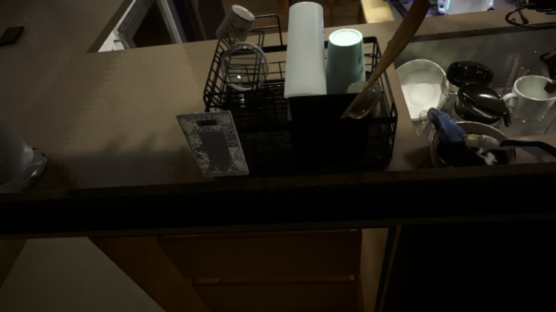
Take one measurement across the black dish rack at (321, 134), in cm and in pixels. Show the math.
True size ≈ 37.3 cm
Opposite edges: (204, 101), (395, 137)
Size in the image = √((395 - 204)² + (137 - 101)²) = 194 px
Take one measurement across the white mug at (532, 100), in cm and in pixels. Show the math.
True size ≈ 8.9 cm
Opposite edges: (514, 85), (546, 111)
Size in the image = √((546 - 514)² + (111 - 85)²) = 41 px
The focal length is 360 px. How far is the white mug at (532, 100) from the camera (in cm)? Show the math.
Depth = focal length × true size / size in the image = 360 × 8.9 / 41 = 78.1 cm
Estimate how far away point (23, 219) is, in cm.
64.0
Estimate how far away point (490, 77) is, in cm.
77.9
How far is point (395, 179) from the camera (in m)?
0.527
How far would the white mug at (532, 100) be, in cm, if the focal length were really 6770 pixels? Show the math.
Depth = focal length × true size / size in the image = 6770 × 8.9 / 41 = 1469.6 cm
